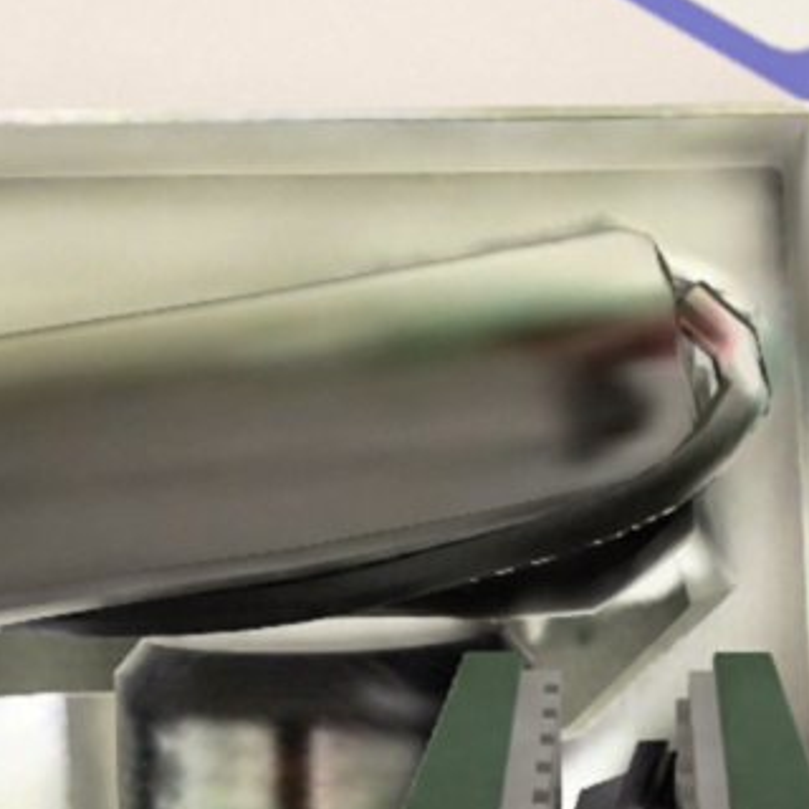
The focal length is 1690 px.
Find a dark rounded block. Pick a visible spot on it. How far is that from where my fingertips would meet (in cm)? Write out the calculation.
Where the fingertips would meet: pixel (618, 803), depth: about 13.5 cm
Dark rounded block: pixel (31, 486), depth: about 14.0 cm
Ahead = object depth - fingertip depth = 14.0 - 13.5 = 0.5 cm
Right of the fingertips: about -4.8 cm
Down from the fingertips: about -2.5 cm
Straight-line distance = sqrt(ahead^2 + right^2 + down^2) = sqrt(0.5^2 + (-4.8)^2 + (-2.5)^2) = 5.4 cm
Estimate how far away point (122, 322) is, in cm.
14.4
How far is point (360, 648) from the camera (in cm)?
14.2
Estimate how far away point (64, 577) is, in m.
0.138
